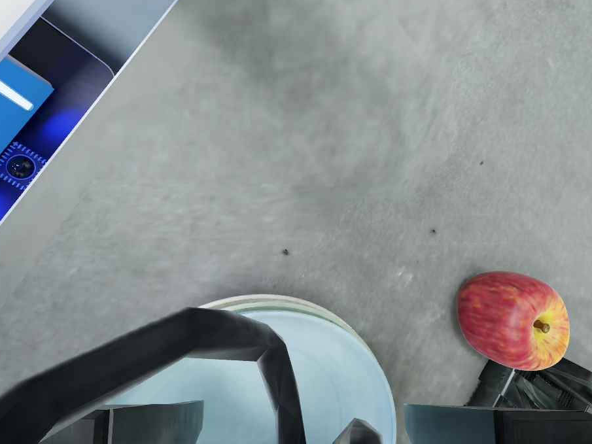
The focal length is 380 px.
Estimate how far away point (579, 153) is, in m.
0.349
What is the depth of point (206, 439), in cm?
22.5
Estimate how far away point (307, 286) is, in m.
0.272
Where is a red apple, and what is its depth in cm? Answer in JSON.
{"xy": [511, 339], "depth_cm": 25.5}
